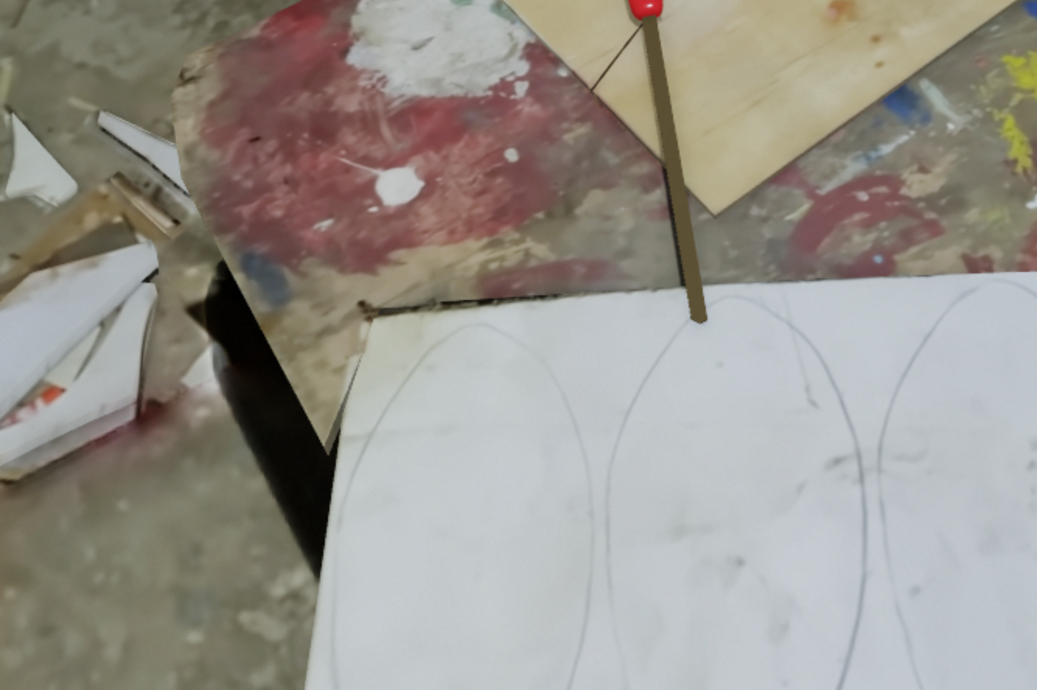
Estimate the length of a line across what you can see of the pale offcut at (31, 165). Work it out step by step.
Actual span: about 4.9 cm
Opposite edges: (6, 188), (46, 152)
Span in pixels = sqrt((46 - 6)^2 + (188 - 152)^2) = 54 px
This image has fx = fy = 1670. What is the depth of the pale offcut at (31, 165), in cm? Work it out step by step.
Distance = focal length * actual span / span in pixels = 1670 * 4.9 / 54 = 151.5 cm
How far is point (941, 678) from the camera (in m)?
0.773
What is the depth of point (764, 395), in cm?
85.7
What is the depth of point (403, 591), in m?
0.834
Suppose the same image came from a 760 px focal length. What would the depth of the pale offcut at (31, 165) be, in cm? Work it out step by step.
Distance = focal length * actual span / span in pixels = 760 * 4.9 / 54 = 69.0 cm
